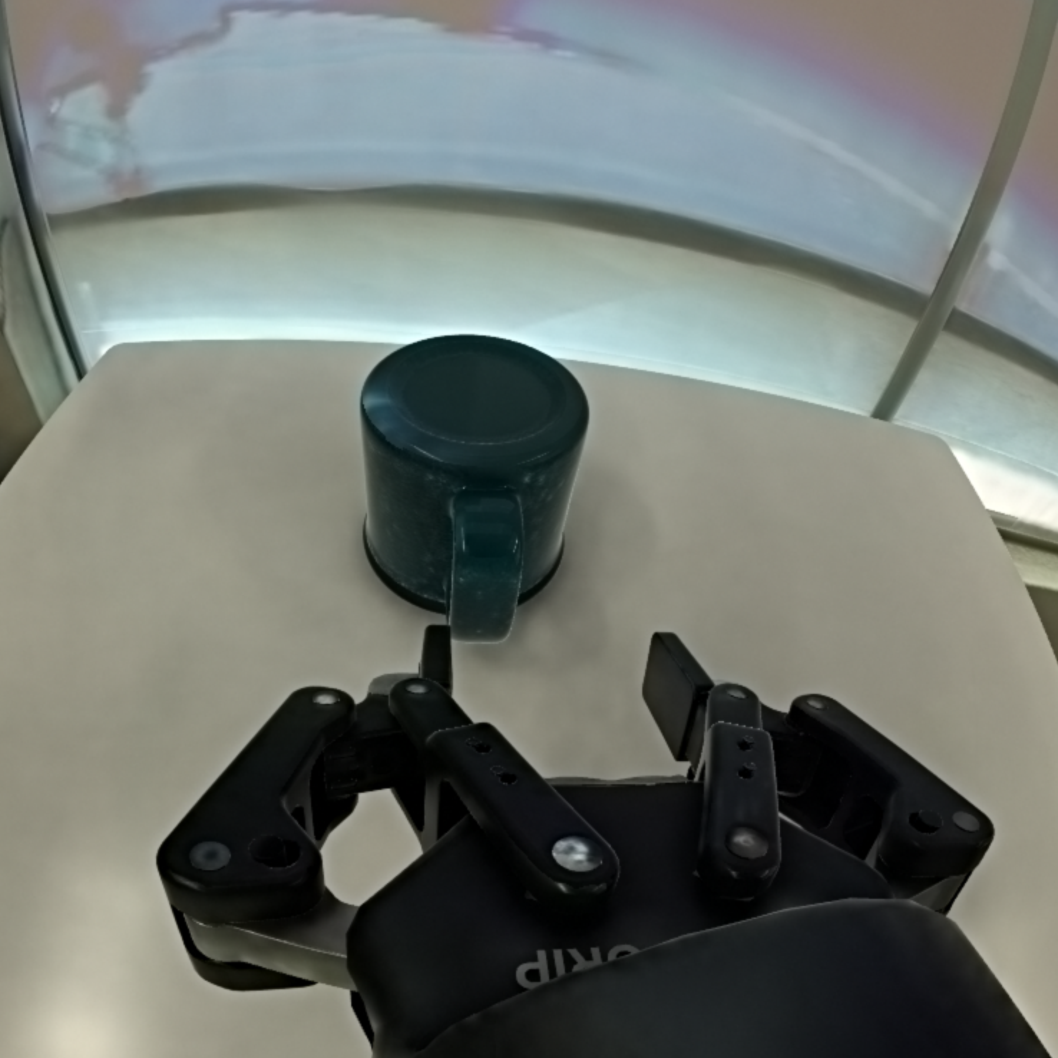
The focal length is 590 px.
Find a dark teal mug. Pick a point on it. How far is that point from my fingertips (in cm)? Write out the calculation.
Where the fingertips would meet: at (547, 653), depth ≈ 17.3 cm
Dark teal mug: at (501, 449), depth ≈ 21.1 cm
Forward = object depth - fingertip depth = 21.1 - 17.3 = 3.8 cm
Right of the fingertips ≈ -1.1 cm
Down from the fingertips ≈ -6.8 cm
Straight-line distance = √(forward² + right² + down²) = √(3.8² + (-1.1)² + (-6.8)²) = 7.9 cm
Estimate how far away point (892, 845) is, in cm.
7.5
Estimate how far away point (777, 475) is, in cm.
35.8
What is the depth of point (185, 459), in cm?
33.7
